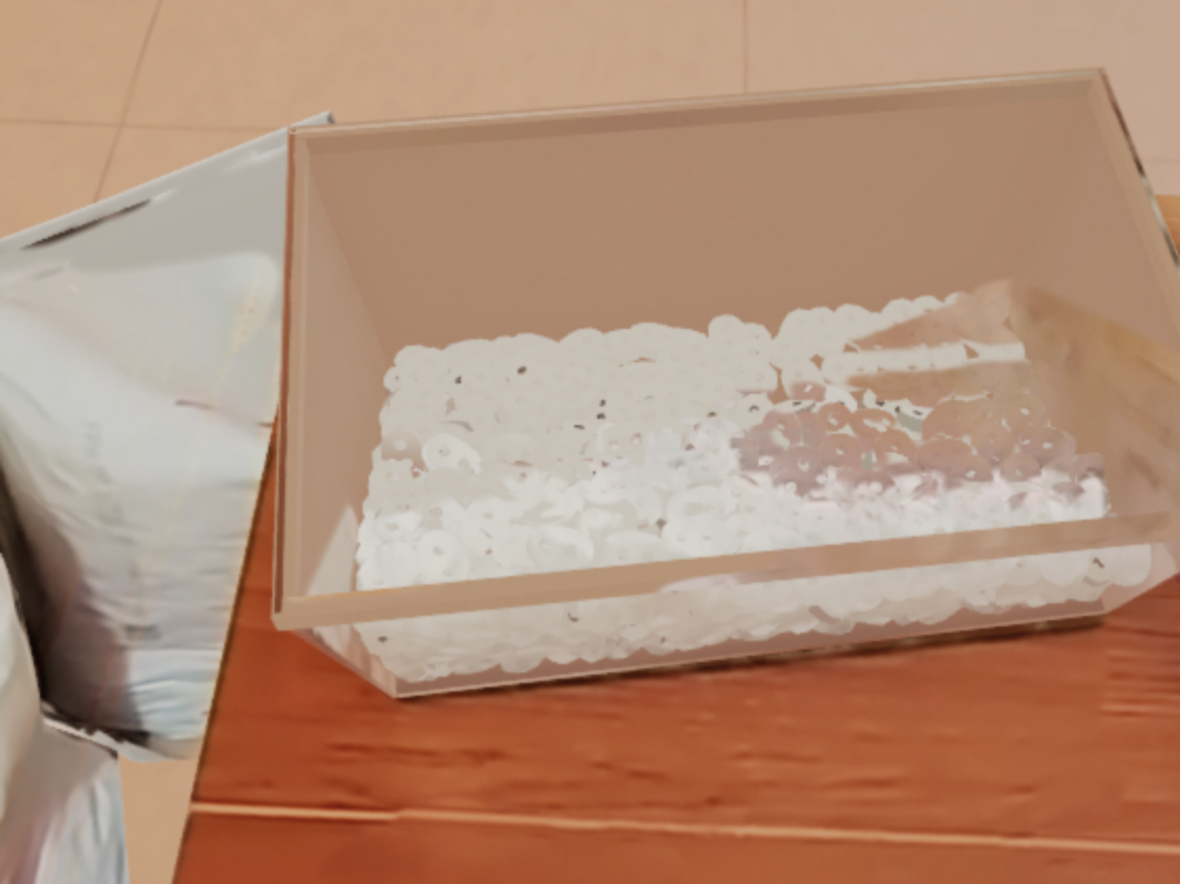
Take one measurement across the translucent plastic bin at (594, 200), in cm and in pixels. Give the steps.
Real size ≈ 19.7 cm
Edge pixels: (741, 94), (782, 651)
Apparent size = √((782 - 741)² + (651 - 94)²) = 559 px
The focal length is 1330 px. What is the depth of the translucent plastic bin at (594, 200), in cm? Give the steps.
Depth = focal length · real size / apparent size = 1330 · 19.7 / 559 = 46.9 cm
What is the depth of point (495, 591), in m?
0.373
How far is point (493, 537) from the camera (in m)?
0.446
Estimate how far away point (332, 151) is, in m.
0.465
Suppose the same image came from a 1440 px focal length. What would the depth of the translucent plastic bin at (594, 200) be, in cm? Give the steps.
Depth = focal length · real size / apparent size = 1440 · 19.7 / 559 = 50.7 cm
